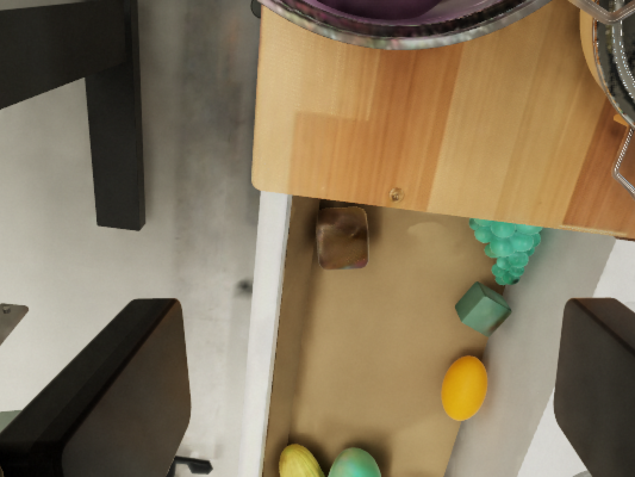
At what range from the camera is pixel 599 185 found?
0.715 feet

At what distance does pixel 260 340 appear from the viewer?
282 millimetres

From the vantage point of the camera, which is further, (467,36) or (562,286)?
(562,286)

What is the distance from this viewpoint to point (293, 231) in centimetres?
29.9

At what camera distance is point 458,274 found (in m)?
0.347

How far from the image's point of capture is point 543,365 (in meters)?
0.284

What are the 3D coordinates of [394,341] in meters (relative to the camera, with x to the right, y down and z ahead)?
(0.055, 0.073, 0.370)

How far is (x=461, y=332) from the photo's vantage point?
0.367m

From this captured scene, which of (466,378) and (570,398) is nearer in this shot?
(570,398)

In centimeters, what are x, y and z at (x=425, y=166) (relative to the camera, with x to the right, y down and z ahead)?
(4.5, -3.0, 21.9)

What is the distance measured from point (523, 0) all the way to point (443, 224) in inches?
8.12

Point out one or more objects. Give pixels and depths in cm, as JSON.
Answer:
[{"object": "brown cube", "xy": [340, 228], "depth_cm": 29.7}, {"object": "green block", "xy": [484, 302], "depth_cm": 33.3}, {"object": "egg-shaped toy", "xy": [461, 402], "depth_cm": 35.5}]

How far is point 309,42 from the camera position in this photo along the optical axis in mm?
200

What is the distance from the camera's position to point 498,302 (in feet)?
1.100

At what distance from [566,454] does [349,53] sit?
24.7 cm

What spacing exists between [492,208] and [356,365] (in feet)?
0.628

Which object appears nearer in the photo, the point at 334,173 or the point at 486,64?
the point at 486,64

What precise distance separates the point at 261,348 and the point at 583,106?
0.192m
